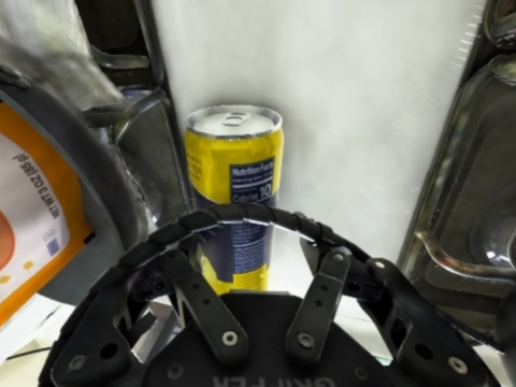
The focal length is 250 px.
Measured from the fingertips in the gripper frame, the grate at 138,108 lies 7.1 cm to the left, 7.9 cm up and 0.9 cm forward.
Projected onto the approach axis, the distance from the fingertips to the point at 217,5 comes to 1.4 cm.
To be in line with the point at 106,97, the fingertips should slide 9.3 cm to the left.
The forward distance from the fingertips along the gripper's pointing direction to the point at 203,83 is 2.4 cm.
To bring the jaws onto the point at 203,83 vertically in the wrist view, the gripper should travel 9.3 cm up.
